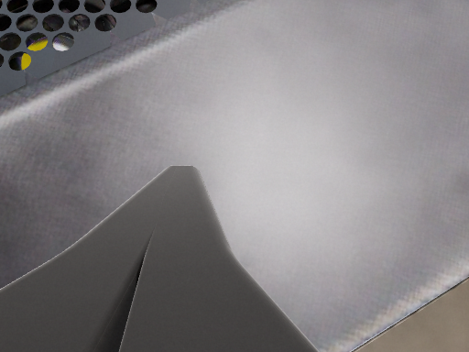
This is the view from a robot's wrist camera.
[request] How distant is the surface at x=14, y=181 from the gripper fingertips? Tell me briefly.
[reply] The separation between the fingertips and the surface at x=14, y=181 measures 4.6cm.
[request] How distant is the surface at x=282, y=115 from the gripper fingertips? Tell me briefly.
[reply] The separation between the fingertips and the surface at x=282, y=115 measures 4.1cm.
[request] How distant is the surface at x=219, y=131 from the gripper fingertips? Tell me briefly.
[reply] The separation between the fingertips and the surface at x=219, y=131 measures 3.4cm.
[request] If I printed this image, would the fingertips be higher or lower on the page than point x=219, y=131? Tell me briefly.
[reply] In the image, the fingertips appear lower than point x=219, y=131.
